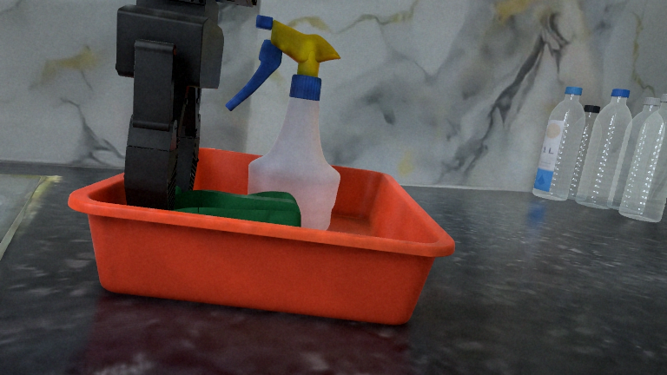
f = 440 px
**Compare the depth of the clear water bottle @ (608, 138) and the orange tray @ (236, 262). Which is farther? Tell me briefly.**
The clear water bottle is further away.

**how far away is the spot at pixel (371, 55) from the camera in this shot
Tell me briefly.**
Somewhere near 75.6 centimeters.

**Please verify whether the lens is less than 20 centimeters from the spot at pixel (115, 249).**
No.

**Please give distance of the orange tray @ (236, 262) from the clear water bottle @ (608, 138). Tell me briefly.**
88.5 centimeters or so.

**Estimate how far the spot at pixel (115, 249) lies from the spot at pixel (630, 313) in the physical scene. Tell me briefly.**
The distance is about 40.6 centimeters.

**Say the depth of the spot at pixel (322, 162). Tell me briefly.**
It's roughly 45.0 centimeters from the lens.

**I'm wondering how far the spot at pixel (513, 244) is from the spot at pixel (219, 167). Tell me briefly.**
Estimated: 37.1 centimeters.

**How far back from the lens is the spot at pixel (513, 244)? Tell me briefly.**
Approximately 54.3 centimeters.

